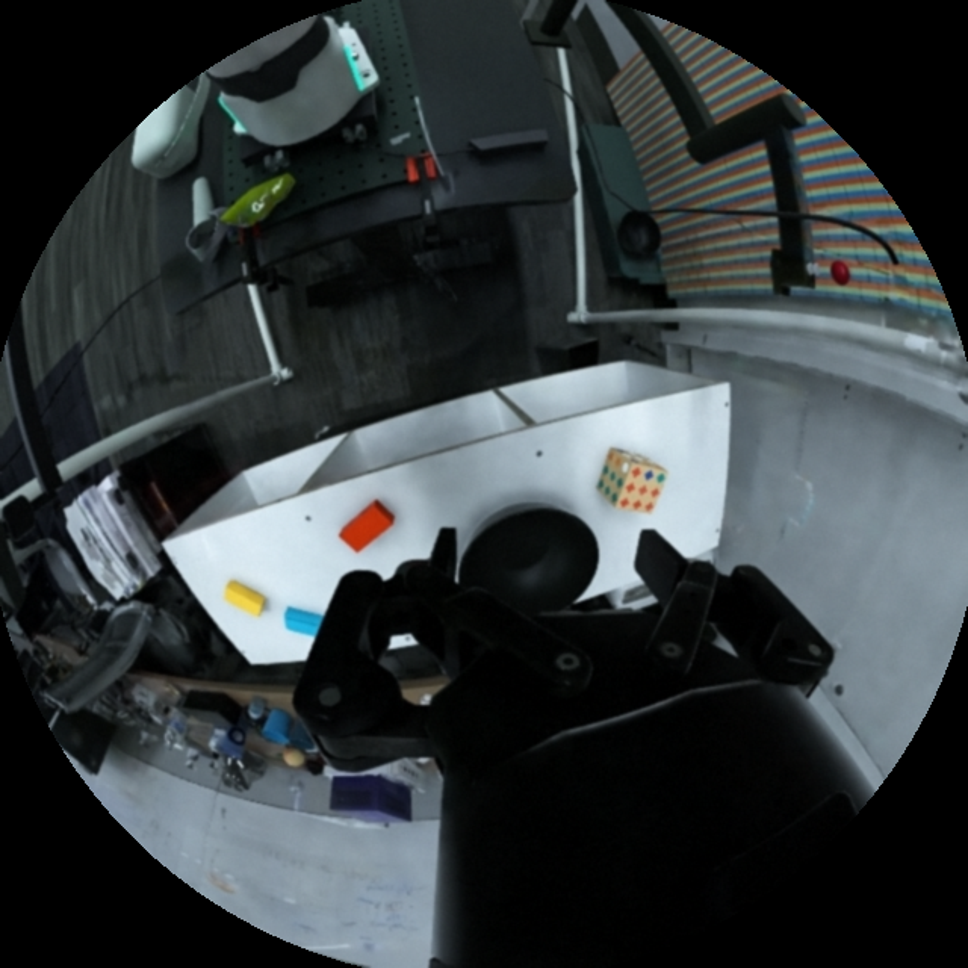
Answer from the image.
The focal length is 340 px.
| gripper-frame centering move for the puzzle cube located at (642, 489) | right 15.1 cm, down 4.0 cm |
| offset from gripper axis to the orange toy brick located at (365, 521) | left 17.0 cm, down 7.8 cm |
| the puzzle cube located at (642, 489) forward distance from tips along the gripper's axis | 20.3 cm |
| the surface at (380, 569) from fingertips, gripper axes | left 17.3 cm, down 16.4 cm, forward 23.5 cm |
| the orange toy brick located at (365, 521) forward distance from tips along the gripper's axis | 20.0 cm |
